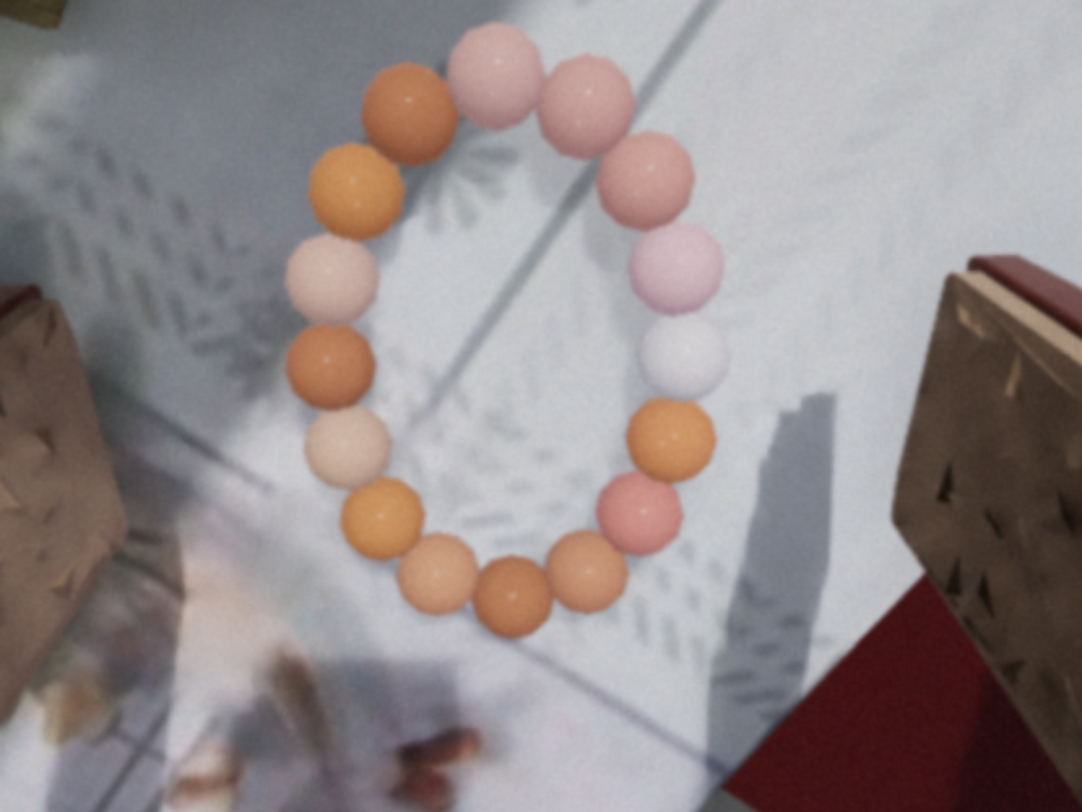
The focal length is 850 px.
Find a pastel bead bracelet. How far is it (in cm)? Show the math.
Pixel: (687, 261)
Edges: (417, 65), (598, 611)
Size in the image = sqrt((598 - 417)^2 + (611 - 65)^2) = 575 px
Physical size: about 5.5 cm
Distance from the camera = focal length * physical size / size in the image = 850 * 5.5 / 575 = 8.1 cm
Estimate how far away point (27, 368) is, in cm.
6.1
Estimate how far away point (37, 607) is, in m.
0.062
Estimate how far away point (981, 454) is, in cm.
5.8
